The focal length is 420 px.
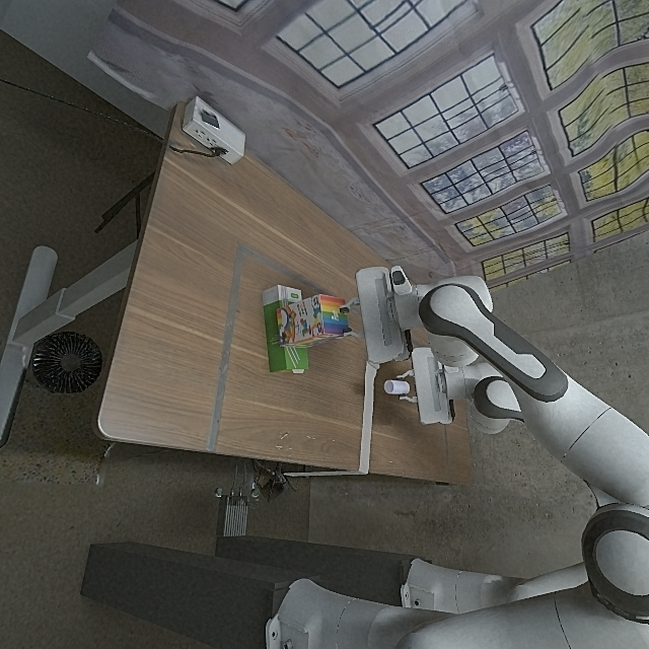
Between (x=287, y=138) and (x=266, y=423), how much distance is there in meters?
0.691

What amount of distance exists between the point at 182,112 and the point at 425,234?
2.592ft

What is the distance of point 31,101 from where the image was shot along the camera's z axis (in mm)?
1539

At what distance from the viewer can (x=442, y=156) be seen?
103.5cm

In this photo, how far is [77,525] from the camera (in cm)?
134.9

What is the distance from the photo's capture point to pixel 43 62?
1604mm

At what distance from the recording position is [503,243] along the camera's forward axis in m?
1.405

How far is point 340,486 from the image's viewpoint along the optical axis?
207.8 cm

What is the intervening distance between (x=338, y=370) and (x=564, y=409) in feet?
2.101

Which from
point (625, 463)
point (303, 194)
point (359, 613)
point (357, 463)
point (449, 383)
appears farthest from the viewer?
point (303, 194)

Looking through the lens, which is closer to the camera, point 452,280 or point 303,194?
point 452,280

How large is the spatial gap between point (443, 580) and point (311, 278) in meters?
0.894

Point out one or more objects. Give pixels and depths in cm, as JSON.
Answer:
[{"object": "black disc", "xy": [52, 361], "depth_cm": 132.3}, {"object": "toy box", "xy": [327, 323], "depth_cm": 86.4}, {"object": "green box", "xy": [275, 299], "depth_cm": 96.9}]

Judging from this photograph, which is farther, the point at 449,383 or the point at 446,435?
the point at 446,435

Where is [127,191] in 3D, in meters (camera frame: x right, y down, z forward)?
(-0.827, -0.559, 1.757)

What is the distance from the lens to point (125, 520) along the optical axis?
1462 mm

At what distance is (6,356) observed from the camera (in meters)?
1.279

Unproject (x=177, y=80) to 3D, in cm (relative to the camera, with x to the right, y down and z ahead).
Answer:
(-31.2, -51.8, 89.0)
